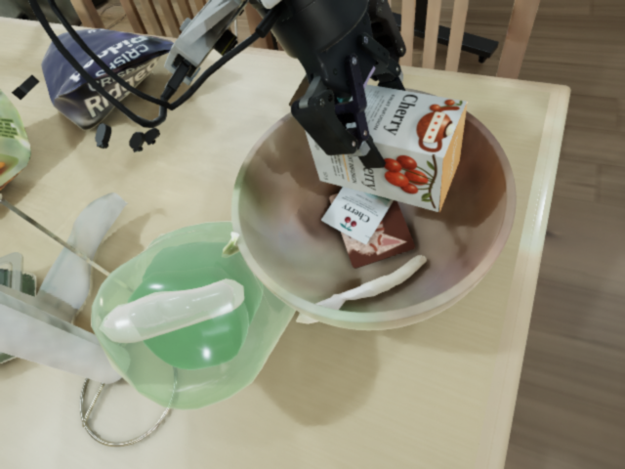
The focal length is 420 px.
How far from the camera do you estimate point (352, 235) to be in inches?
19.91

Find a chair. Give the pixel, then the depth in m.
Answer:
(513,52), 0.688 m

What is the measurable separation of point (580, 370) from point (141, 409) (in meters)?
1.091

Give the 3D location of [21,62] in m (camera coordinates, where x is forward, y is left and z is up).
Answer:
(0.867, 0.606, 0.359)

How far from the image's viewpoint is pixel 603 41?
1609 millimetres

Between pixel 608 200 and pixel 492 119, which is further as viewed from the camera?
pixel 608 200

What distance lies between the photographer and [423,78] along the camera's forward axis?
0.645m

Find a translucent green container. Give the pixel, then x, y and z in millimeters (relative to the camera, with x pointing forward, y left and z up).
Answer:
[190, 336], at (342, 100, -84)

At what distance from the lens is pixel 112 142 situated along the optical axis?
0.698m

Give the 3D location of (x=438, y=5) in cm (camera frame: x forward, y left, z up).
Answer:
(71.0, -21.6, 39.1)

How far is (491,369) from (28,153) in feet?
2.397

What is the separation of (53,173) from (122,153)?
12.1 centimetres

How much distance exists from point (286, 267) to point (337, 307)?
0.079m

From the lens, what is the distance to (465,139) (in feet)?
1.471

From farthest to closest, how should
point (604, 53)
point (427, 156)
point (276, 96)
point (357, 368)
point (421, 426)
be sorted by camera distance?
point (604, 53) → point (276, 96) → point (357, 368) → point (421, 426) → point (427, 156)

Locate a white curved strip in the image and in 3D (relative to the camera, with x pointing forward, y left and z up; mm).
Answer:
(377, 286), at (446, -70, -56)

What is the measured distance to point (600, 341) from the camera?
1106 millimetres

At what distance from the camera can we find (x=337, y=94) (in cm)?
34.1

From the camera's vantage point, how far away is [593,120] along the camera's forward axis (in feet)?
4.734

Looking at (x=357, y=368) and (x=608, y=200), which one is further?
(x=608, y=200)
